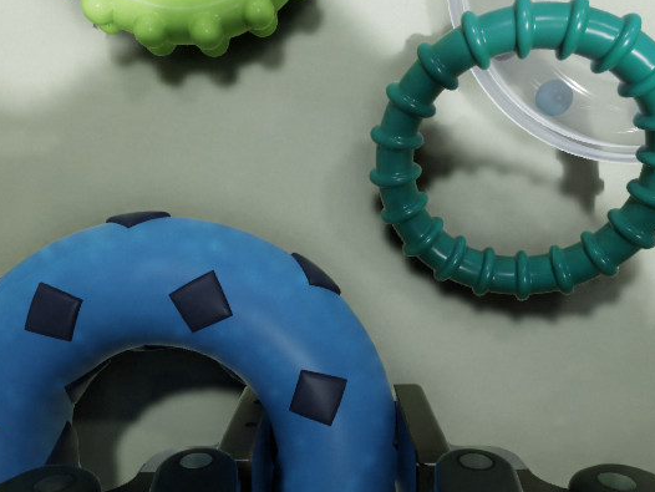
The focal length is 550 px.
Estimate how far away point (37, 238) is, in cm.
13.1
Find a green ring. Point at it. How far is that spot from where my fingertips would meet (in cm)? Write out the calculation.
Where the fingertips would meet: at (334, 427), depth ≈ 12.8 cm
Green ring: at (498, 36), depth ≈ 9.8 cm
Forward = object depth − fingertip depth = 9.8 − 12.8 = -3.0 cm
Right of the fingertips ≈ 2.9 cm
Down from the fingertips ≈ -7.8 cm
Distance = √(forward² + right² + down²) = √((-3.0)² + 2.9² + (-7.8)²) = 8.8 cm
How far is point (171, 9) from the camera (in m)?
0.12
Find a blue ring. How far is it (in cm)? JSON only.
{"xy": [300, 358], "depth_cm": 10.1}
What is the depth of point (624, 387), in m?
0.14
